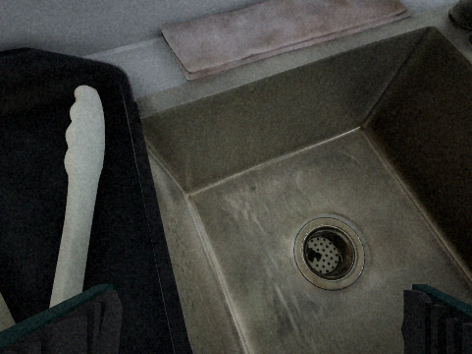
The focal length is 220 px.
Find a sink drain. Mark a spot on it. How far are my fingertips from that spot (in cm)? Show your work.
Where the fingertips would meet: pixel (262, 328), depth ≈ 6.3 cm
Sink drain: pixel (353, 274), depth ≈ 33.9 cm
Forward = object depth - fingertip depth = 33.9 - 6.3 = 27.6 cm
Right of the fingertips ≈ 14.2 cm
Down from the fingertips ≈ 7.8 cm
Straight-line distance = sqrt(forward^2 + right^2 + down^2) = sqrt(27.6^2 + 14.2^2 + 7.8^2) = 32.0 cm
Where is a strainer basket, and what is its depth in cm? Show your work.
Pixel: (330, 265)
Edges: (328, 231), (328, 276)
Size in the image = 276 - 231 = 45 px
Actual size ≈ 7.6 cm
Depth = focal length * actual size / size in the image = 220 * 7.6 / 45 = 37.2 cm
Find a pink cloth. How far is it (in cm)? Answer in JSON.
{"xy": [304, 11], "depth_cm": 25.2}
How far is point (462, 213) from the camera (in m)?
0.32
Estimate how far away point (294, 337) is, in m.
0.30
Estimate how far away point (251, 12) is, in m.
0.24
